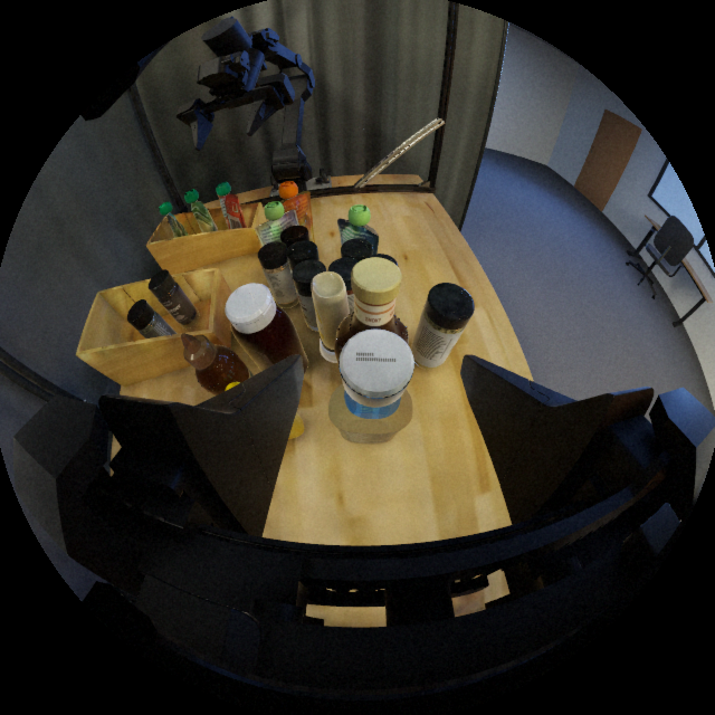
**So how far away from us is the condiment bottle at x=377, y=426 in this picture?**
19.8 cm

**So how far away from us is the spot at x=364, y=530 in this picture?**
26.4 cm

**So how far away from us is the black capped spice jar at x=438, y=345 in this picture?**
29.6 cm

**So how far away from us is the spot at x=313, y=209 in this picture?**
57.0 cm

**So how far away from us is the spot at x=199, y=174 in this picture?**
70.3 cm

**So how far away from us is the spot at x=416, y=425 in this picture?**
32.6 cm

